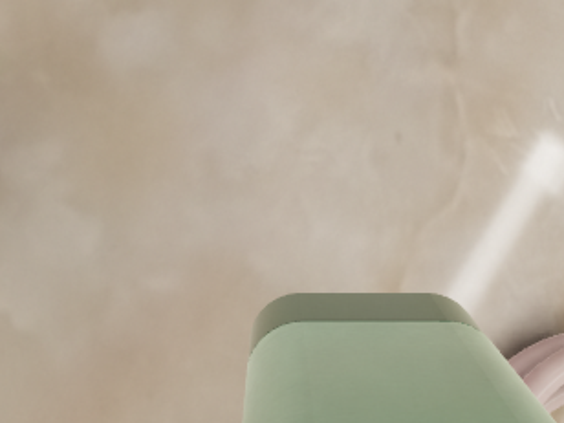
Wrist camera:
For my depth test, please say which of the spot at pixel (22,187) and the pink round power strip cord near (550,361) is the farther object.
The pink round power strip cord near (550,361) is more distant.
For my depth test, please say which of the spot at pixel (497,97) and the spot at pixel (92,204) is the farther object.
The spot at pixel (497,97) is more distant.
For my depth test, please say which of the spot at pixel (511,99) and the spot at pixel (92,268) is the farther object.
The spot at pixel (511,99) is more distant.
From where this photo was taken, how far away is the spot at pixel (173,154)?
Its depth is about 0.198 m.
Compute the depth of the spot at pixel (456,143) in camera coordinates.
It's about 0.226 m away.
